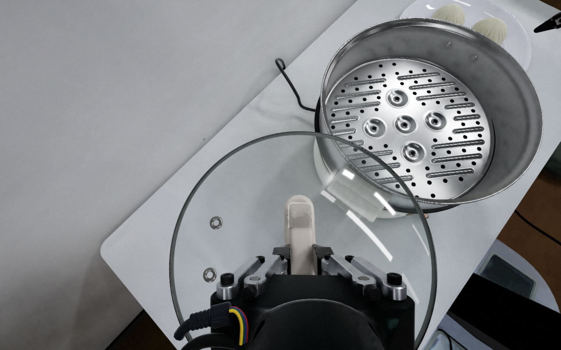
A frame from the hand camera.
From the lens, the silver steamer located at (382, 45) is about 42.9cm away.
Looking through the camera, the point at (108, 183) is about 44.7cm away.
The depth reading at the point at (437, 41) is 41.2cm.
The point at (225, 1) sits 38.3cm from the camera.
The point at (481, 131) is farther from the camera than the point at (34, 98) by 13.0cm.
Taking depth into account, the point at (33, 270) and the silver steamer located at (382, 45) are 73.4cm apart.
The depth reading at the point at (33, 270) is 44.5cm.
